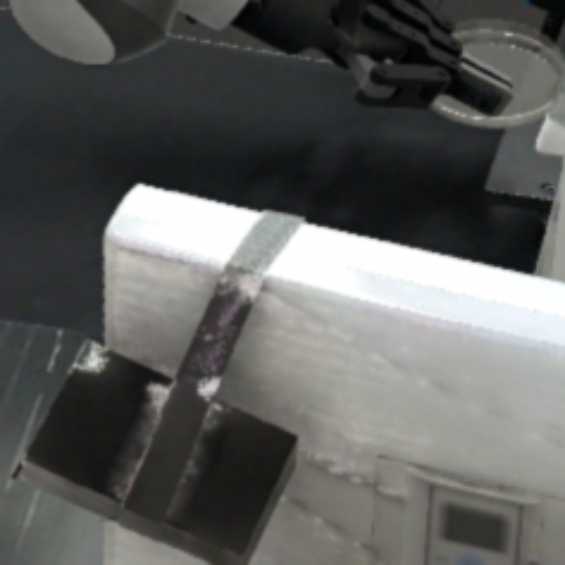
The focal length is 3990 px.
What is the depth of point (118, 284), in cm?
165.2
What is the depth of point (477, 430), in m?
1.642
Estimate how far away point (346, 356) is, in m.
1.637
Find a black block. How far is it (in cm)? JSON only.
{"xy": [82, 423], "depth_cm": 162.6}
